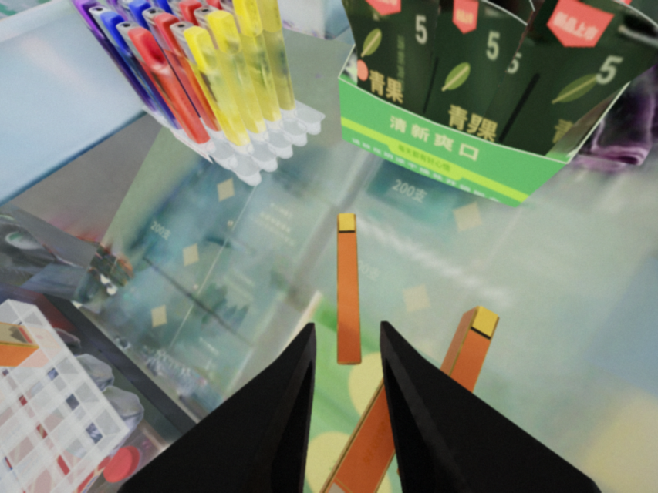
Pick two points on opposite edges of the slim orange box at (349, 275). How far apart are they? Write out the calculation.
Physical size ~ 8.1 cm
Edges: (349, 213), (349, 364)
Apparent size = 364 - 213 = 151 px
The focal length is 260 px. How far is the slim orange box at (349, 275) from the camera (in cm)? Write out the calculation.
Depth = focal length * physical size / apparent size = 260 * 8.1 / 151 = 13.9 cm
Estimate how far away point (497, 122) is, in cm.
15.0
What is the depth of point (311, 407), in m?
0.097
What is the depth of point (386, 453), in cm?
10.4
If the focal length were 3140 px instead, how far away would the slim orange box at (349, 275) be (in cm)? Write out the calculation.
Depth = focal length * physical size / apparent size = 3140 * 8.1 / 151 = 168.4 cm
